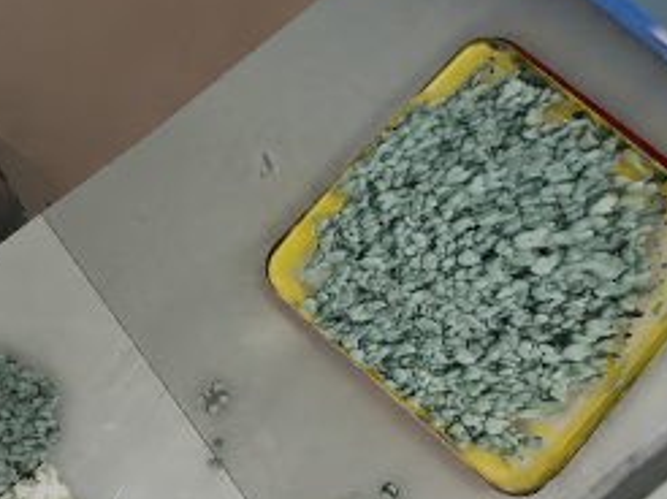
[INFO] camera depth of the spot at pixel (473, 164): 0.637 metres
[INFO] camera-to-spot at pixel (291, 58) distance: 0.694 metres
[INFO] estimated 3D distance, the spot at pixel (115, 299) to the spot at pixel (473, 164): 0.271 metres
[INFO] depth of the spot at pixel (627, 383): 0.587 metres
[INFO] the spot at pixel (248, 229) distance from lens: 0.665 metres
[INFO] viewer distance to the spot at pixel (340, 362): 0.632 metres
[INFO] distance camera to the spot at pixel (359, 381): 0.627 metres
